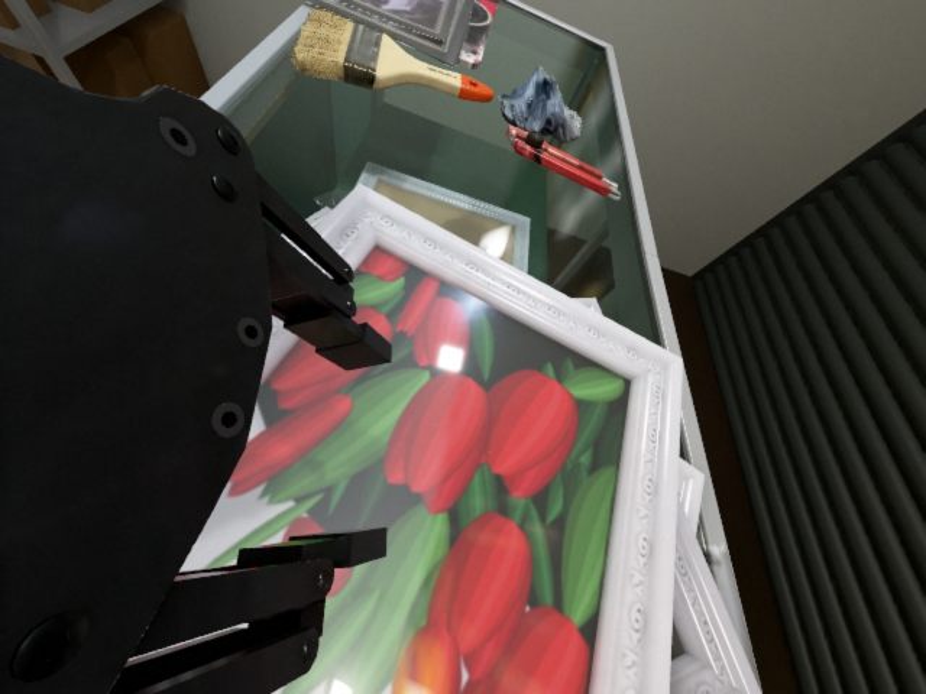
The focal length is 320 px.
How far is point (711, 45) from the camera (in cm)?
125.5
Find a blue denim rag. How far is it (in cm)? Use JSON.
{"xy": [540, 109], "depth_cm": 40.4}
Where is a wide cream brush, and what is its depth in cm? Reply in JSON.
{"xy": [346, 41], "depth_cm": 37.0}
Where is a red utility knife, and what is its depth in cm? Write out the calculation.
Pixel: (530, 151)
Edges: (506, 132), (617, 187)
Size in pixels = √((617 − 506)² + (187 − 132)²) = 124 px
True size ≈ 15.8 cm
Distance from the camera = focal length × true size / size in pixels = 320 × 15.8 / 124 = 40.8 cm
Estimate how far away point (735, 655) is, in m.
0.174
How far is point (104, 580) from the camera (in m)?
0.033
